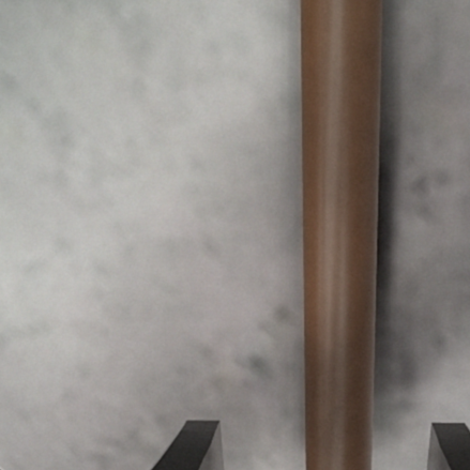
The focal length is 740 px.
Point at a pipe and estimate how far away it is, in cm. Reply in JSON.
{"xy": [353, 163], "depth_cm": 13.1}
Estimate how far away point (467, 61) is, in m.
0.139
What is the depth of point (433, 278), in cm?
15.3
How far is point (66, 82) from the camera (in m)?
0.141
